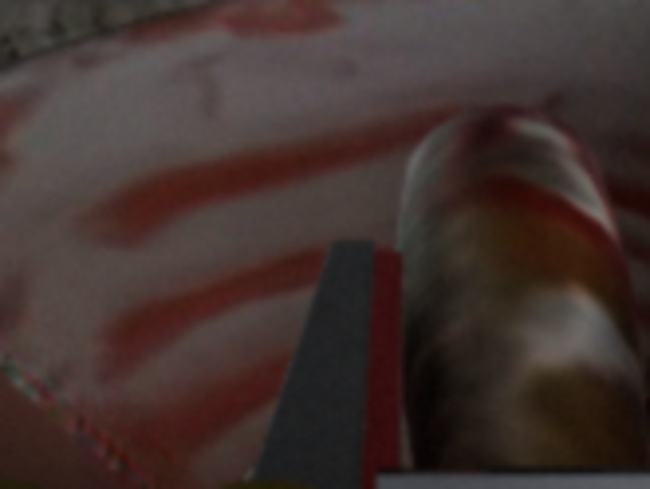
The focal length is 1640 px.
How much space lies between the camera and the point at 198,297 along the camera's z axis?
1.360ft

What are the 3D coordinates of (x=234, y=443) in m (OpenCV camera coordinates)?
(-0.023, 0.051, 0.423)

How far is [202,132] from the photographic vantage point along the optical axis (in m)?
0.403

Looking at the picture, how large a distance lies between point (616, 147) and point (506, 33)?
0.038 metres

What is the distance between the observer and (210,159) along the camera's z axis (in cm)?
40.5

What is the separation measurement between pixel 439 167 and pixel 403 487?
0.160 metres

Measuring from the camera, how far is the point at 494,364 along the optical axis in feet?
0.543

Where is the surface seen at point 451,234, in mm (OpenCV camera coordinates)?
(15, -1, 190)

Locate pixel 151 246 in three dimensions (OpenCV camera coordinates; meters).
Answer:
(-0.043, 0.000, 0.408)

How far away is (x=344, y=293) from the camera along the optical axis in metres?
0.166

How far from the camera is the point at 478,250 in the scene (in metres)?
0.184

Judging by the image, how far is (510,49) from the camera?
15.16 inches

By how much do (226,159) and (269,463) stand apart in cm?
27.4

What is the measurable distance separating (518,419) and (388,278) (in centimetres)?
2.3

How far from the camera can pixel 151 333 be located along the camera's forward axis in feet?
1.356

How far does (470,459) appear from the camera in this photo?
0.156 metres
